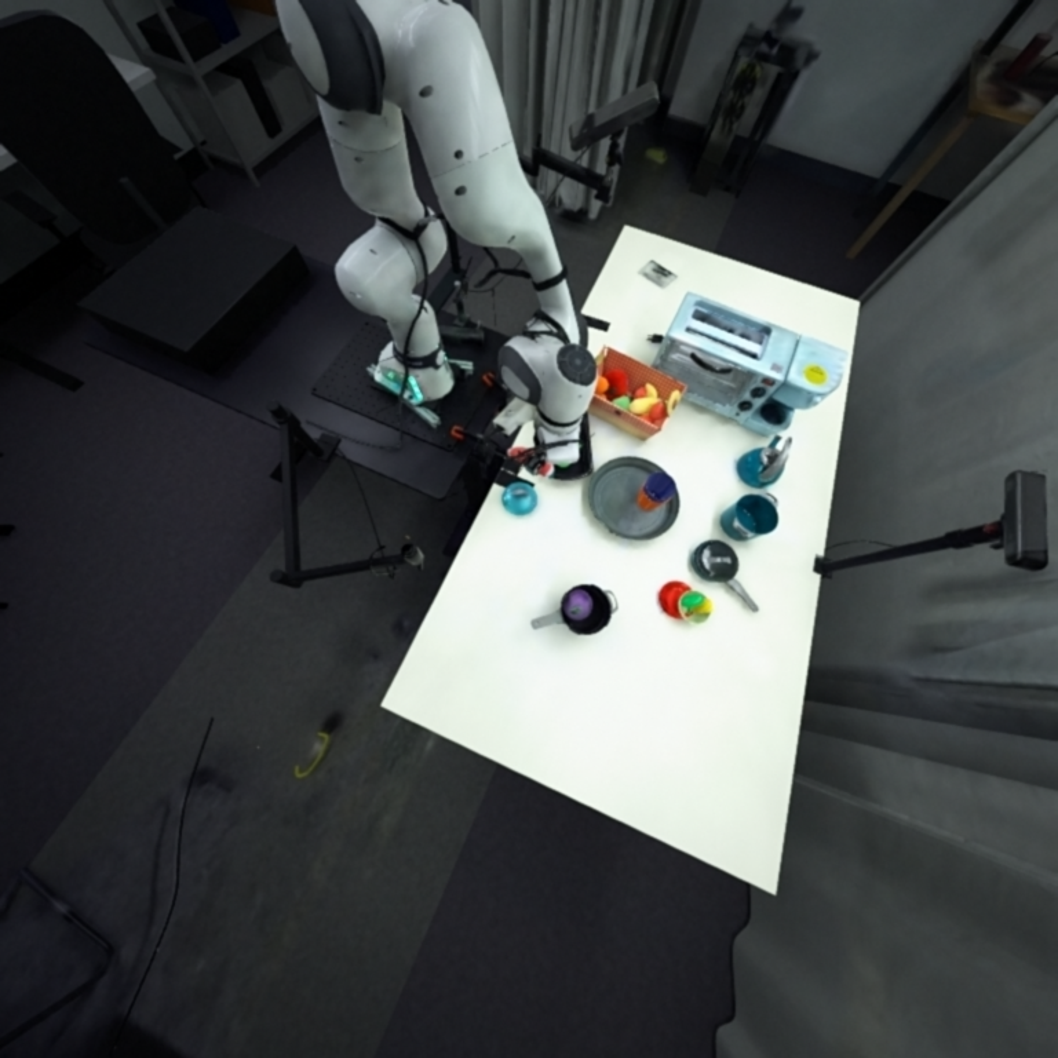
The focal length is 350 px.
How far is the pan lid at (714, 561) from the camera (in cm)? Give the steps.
Actual size ≈ 10.9 cm
Edge pixels: (696, 561), (738, 561)
Apparent size = 738 − 696 = 42 px
Distance = focal length × actual size / apparent size = 350 × 10.9 / 42 = 90.8 cm
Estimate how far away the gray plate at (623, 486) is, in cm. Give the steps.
Actual size ≈ 25.1 cm
Edge pixels: (592, 477), (676, 519)
Apparent size = √((676 − 592)² + (519 − 477)²) = 94 px
Distance = focal length × actual size / apparent size = 350 × 25.1 / 94 = 93.5 cm
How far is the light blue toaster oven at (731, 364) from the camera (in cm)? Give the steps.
Actual size ≈ 43.0 cm
Edge pixels: (664, 337), (822, 400)
Apparent size = √((822 − 664)² + (400 − 337)²) = 170 px
Distance = focal length × actual size / apparent size = 350 × 43.0 / 170 = 88.5 cm
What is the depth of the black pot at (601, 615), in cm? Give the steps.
Actual size ≈ 11.7 cm
Edge pixels: (574, 585), (574, 632)
Apparent size = 632 − 585 = 47 px
Distance = focal length × actual size / apparent size = 350 × 11.7 / 47 = 87.1 cm
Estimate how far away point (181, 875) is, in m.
1.276
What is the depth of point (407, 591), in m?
1.642
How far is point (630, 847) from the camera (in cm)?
136.3
